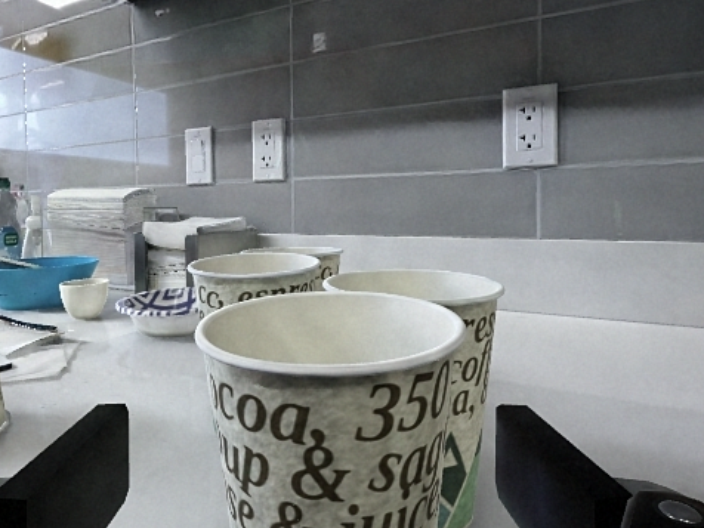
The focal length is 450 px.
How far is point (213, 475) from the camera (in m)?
0.259
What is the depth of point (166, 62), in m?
0.952
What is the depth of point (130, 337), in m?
0.535
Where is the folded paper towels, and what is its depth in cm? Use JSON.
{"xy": [92, 191], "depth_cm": 92.3}
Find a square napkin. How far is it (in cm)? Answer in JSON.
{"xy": [167, 229], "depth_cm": 73.4}
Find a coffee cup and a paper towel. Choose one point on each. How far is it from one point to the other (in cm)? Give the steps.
Coffee cup: pixel (283, 392), depth ≈ 11.5 cm
Paper towel: pixel (33, 361), depth ≈ 44.8 cm
Offset across the image ≈ 28.6 cm
Depth offset = 44.8 − 11.5 = 33.3 cm
Straight-line distance = √(offset across the image² + depth offset²) = √(28.6² + 33.3²) = 43.9 cm
